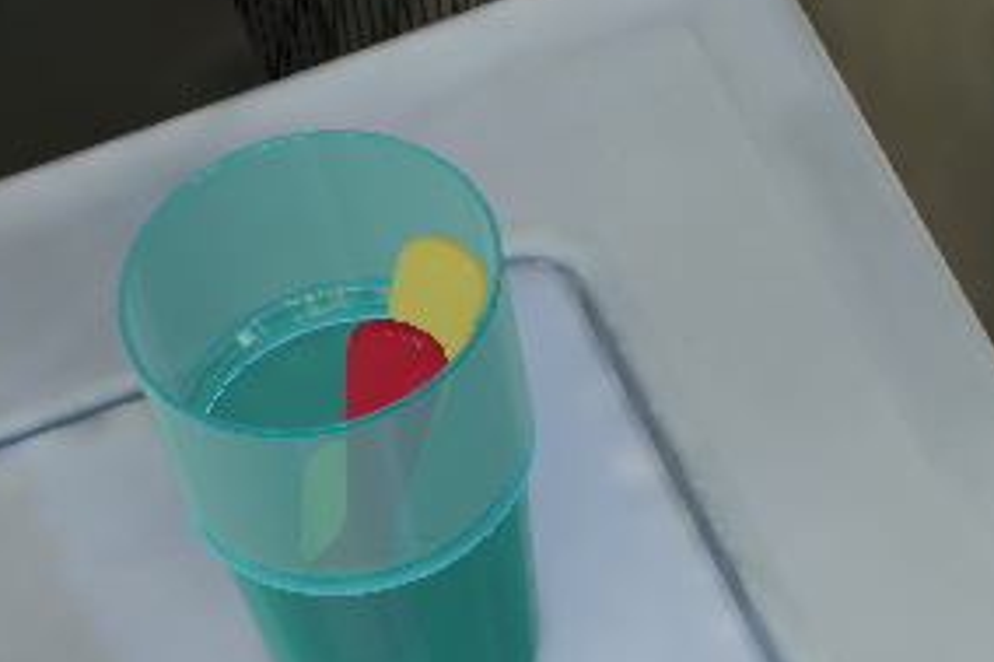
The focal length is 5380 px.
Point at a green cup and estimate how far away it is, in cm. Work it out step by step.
Position in the image: (351, 579)
Opposite edges: (182, 504), (527, 379)
Size in pixels = sqrt((527 - 182)**2 + (504 - 379)**2) = 367 px
Actual size ~ 8.3 cm
Distance from the camera = focal length * actual size / size in pixels = 5380 * 8.3 / 367 = 121.7 cm
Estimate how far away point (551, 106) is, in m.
1.399
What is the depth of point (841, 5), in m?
1.652
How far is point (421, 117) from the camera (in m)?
1.403
